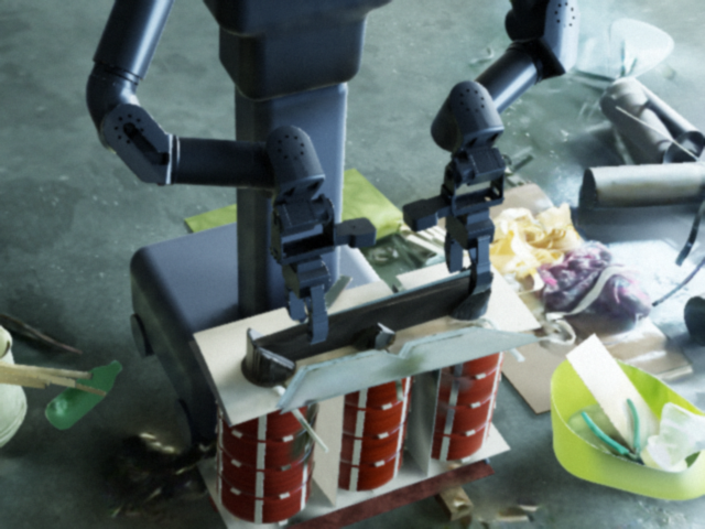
From the look of it, the cream strip near column 597, row 377 is 9.5 feet from the camera.
Of the pair the translucent plastic bag near column 673, row 429 and the grey metal strip near column 315, row 385, the one farther out is the translucent plastic bag.
Straight-line distance, the grey metal strip near column 315, row 385 to the dark curved block near column 267, row 368: 0.4 feet.
Relative to the camera, pixel column 239, row 283 sits at a depth of 9.1 feet.
The distance from the camera to the dark curved block near column 267, row 368 is 7.8 feet.
The photo places pixel column 280, row 384 at a depth of 7.9 feet.
